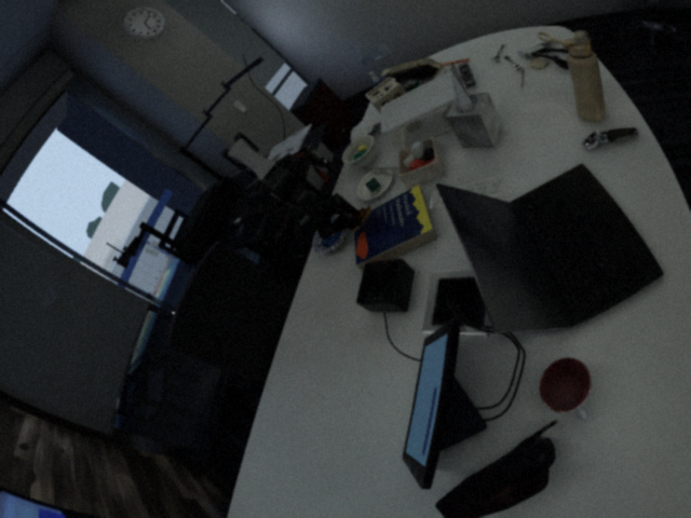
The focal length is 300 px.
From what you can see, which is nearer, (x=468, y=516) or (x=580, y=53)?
(x=468, y=516)

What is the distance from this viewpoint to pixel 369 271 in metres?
0.769

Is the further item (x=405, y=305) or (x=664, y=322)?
(x=405, y=305)

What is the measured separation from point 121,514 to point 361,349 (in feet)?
4.959

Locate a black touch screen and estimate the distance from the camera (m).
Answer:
(443, 400), 0.388 m

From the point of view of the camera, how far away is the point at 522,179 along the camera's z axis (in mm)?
671

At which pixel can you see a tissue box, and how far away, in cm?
(473, 130), 75.9 cm

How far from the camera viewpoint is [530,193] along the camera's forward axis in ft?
2.043

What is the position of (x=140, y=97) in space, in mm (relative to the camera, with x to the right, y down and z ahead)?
(-1473, -1162, 1593)

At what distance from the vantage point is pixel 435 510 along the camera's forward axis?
43.0 cm

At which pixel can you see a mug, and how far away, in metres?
(563, 378), 0.417 metres

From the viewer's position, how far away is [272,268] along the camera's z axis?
270.1cm

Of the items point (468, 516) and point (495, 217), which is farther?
point (495, 217)

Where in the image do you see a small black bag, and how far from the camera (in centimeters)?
(481, 501), 30.4 centimeters

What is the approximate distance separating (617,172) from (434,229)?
0.521 meters

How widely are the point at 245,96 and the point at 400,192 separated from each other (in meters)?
1.819

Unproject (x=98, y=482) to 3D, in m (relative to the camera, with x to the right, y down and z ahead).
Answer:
(-1.347, 1.223, 0.907)

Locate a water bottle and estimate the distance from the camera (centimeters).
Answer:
[582, 65], 45.7 centimeters

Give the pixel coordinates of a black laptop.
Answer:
(538, 277)

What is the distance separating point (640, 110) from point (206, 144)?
302.0 centimetres

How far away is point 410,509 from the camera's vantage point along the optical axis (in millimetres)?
458

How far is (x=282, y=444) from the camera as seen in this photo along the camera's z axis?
0.747 meters

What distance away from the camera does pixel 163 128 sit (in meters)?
1.888
